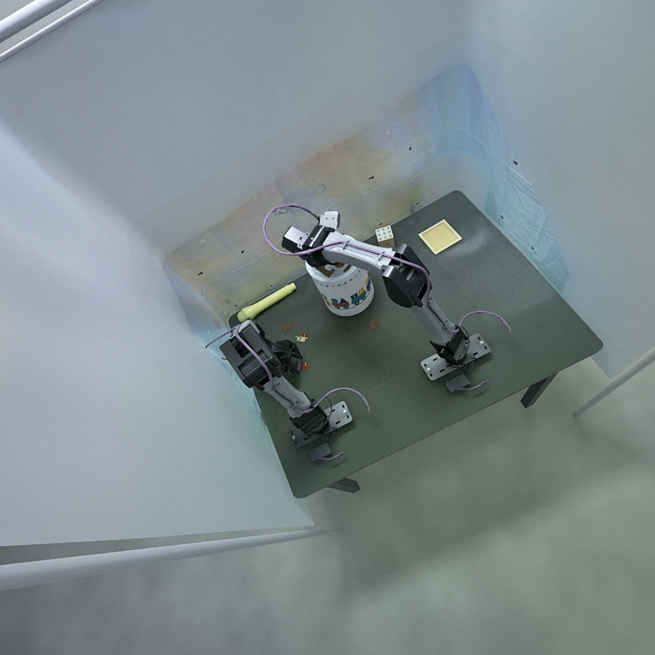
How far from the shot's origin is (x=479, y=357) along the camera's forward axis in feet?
3.795

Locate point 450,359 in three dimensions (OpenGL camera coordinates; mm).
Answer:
(344, -89, -1093)

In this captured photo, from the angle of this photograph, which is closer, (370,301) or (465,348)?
(465,348)

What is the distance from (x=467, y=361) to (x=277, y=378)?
578mm

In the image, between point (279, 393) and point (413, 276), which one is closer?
point (413, 276)

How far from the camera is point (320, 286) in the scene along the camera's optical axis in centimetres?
125.6

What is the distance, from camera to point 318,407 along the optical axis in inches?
43.67

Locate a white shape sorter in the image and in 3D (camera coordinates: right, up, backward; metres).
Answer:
(339,276), at (0.036, 0.156, -1.185)

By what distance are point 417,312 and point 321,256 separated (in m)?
0.276

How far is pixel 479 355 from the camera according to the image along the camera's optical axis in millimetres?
1159

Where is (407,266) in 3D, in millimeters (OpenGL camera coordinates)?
(187, 143, -918)

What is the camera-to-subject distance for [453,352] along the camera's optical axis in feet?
3.489

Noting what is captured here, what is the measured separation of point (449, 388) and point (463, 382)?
0.148 feet

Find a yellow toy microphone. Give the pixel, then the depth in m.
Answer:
(283,291), 1.458 m

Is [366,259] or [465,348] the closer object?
[366,259]

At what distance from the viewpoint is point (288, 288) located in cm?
145.9

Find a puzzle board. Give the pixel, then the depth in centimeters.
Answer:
[444,240], 139.5 centimeters

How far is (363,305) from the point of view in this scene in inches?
52.95

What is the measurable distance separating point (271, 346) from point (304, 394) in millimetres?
202

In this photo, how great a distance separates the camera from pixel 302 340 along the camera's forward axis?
137.8 cm
